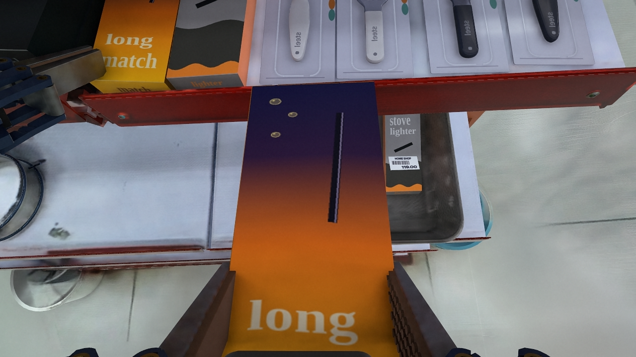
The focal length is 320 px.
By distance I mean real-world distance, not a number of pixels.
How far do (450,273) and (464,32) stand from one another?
3.342ft

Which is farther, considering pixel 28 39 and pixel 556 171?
pixel 556 171

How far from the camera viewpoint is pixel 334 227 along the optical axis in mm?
146

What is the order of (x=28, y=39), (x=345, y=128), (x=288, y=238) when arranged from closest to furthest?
(x=288, y=238), (x=345, y=128), (x=28, y=39)

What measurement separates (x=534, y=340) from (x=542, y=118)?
0.835 meters

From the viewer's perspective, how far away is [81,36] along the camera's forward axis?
11.07 inches

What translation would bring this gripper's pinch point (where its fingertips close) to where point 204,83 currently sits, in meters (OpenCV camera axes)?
(-0.098, -0.131, 0.128)

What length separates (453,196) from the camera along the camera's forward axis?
516mm

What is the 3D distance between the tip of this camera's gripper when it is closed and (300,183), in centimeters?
4.5

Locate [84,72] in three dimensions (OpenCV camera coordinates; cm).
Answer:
(-18.8, -8.6, 25.5)

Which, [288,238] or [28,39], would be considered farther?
[28,39]

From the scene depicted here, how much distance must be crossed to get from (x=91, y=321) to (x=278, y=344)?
1372mm

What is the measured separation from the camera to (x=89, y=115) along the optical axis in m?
0.303

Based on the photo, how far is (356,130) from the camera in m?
0.173

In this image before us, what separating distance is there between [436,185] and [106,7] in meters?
0.519

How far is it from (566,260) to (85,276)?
167.4cm

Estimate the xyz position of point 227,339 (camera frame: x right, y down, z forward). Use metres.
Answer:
(-0.036, 0.063, 0.124)

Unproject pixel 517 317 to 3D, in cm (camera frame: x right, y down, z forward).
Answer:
(67.8, 47.2, 107.7)

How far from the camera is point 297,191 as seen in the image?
0.156 m

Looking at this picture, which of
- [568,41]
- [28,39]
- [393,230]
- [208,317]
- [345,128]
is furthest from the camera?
[393,230]

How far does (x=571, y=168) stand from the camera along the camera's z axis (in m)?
1.214

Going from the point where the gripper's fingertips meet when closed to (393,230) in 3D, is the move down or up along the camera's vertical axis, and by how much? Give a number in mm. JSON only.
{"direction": "down", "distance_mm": 45}

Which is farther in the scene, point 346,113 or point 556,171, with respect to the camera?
point 556,171

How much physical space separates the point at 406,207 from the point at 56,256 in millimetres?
606

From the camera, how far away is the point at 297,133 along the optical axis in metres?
0.172

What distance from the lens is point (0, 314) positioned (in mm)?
1166

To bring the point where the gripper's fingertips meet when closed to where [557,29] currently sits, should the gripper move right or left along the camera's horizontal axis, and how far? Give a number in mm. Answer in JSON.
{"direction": "right", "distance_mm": 219}
